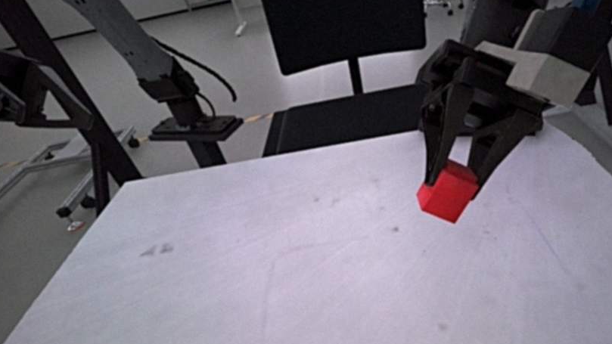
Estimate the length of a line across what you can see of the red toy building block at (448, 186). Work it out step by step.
Real span ≈ 4.9 cm
Edges: (431, 214), (463, 165)
Apparent span = √((463 - 431)² + (214 - 165)²) = 59 px
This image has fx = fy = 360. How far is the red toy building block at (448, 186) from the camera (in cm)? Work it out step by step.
Distance from the camera = focal length × real span / apparent span = 360 × 4.9 / 59 = 29.9 cm
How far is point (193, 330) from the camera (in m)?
0.411
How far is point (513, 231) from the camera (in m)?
0.442
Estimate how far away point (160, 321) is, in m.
0.429
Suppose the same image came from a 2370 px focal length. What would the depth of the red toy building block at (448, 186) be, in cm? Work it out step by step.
Distance from the camera = focal length × real span / apparent span = 2370 × 4.9 / 59 = 196.8 cm
